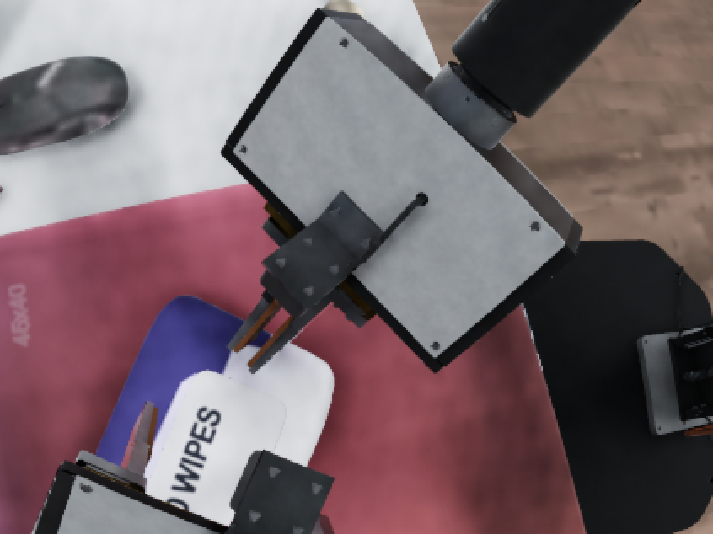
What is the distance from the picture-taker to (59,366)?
363mm

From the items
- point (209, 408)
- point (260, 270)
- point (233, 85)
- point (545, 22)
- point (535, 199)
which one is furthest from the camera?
point (233, 85)

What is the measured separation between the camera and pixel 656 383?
3.050ft

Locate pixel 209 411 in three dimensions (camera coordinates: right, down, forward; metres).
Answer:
(-0.083, 0.083, 0.331)

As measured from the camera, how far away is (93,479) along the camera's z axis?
0.172 m

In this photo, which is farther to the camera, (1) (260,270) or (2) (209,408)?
(1) (260,270)

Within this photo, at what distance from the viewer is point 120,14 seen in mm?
457

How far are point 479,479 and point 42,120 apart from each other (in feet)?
1.314

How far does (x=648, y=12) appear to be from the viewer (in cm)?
172.7

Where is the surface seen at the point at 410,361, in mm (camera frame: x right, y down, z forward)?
(38, 65, 415)

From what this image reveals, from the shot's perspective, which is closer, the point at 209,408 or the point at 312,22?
the point at 312,22

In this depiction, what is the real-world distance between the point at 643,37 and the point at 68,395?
1.890 metres

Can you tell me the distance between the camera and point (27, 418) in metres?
0.348

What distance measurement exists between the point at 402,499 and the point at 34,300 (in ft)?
0.930

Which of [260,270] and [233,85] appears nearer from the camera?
[260,270]

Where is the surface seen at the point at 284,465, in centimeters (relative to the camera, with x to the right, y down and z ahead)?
(-2.3, 6.5, 18.9)

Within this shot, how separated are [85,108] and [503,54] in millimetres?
310

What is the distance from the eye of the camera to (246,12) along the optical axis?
18.96 inches

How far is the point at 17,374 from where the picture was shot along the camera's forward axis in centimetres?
35.5

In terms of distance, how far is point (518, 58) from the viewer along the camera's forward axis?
0.207 metres

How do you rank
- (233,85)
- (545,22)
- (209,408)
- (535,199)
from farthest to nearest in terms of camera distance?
(233,85) > (209,408) > (535,199) > (545,22)

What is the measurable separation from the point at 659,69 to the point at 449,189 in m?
1.769

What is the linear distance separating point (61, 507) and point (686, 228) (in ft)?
5.411
